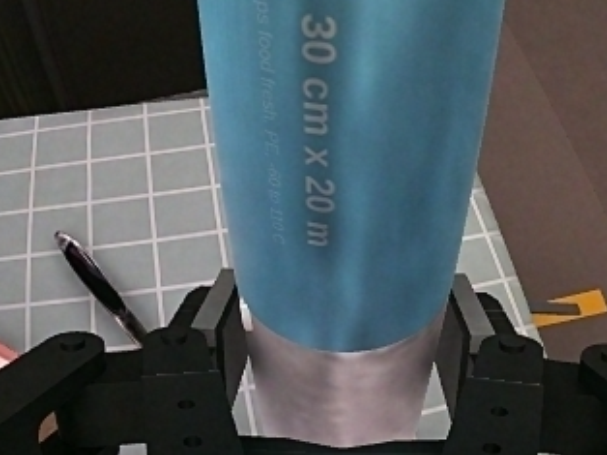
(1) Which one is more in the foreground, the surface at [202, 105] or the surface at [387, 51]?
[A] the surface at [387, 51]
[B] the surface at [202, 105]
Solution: A
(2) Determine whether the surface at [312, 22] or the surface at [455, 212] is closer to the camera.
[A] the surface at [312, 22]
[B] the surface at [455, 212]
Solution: A
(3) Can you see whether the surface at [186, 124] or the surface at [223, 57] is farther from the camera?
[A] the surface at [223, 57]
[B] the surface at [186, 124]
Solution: B
